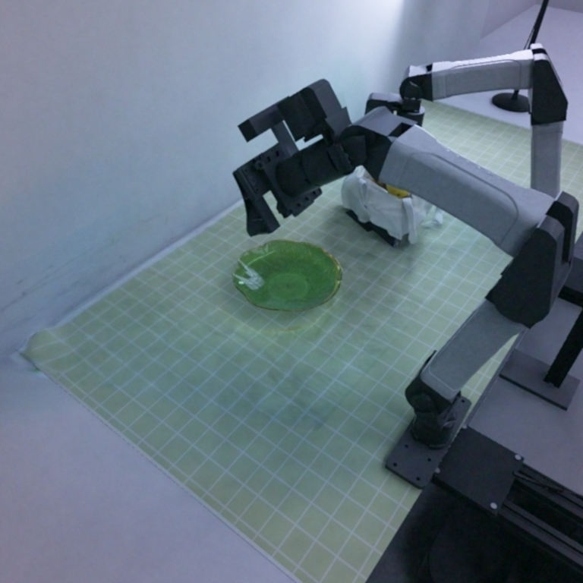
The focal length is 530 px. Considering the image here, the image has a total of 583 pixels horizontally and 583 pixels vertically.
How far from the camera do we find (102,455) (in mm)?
849

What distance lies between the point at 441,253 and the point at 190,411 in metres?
0.698

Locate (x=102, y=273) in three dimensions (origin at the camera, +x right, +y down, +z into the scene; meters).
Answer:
(-0.394, -0.037, 1.115)

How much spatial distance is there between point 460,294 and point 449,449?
390mm

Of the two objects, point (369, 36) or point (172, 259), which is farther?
point (369, 36)

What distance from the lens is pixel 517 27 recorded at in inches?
103.41

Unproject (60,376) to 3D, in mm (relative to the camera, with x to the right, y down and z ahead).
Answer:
(-415, 153, 959)

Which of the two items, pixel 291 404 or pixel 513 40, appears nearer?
pixel 291 404

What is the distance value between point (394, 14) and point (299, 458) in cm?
142.7

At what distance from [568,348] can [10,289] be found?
997 millimetres

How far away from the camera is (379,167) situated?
24.54 inches

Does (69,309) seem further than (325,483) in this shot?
Yes

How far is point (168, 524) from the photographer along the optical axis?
77.0cm

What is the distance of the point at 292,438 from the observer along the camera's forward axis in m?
0.880

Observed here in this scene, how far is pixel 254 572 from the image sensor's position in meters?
0.726

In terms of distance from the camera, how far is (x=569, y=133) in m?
1.765

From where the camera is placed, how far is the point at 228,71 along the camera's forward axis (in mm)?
1169
